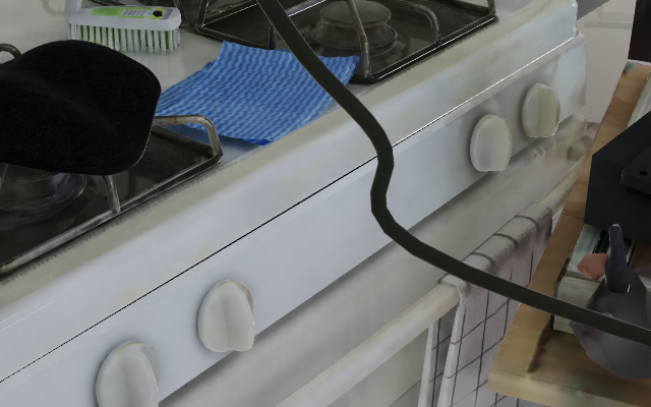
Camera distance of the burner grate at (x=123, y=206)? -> 79.6 cm from the camera.
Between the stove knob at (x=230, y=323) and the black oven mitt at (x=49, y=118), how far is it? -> It's about 18.3 cm.
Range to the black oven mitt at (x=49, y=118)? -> 76.8 cm, roughly.
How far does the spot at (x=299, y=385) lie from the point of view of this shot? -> About 90.9 cm.
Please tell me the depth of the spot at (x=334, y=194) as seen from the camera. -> The camera is 88.3 cm from the spot at (x=334, y=194).
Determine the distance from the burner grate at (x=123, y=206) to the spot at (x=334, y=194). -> My estimate is 16.9 cm.
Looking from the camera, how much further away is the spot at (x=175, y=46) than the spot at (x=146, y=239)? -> 31.3 cm.
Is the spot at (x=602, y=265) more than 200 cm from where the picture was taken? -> No
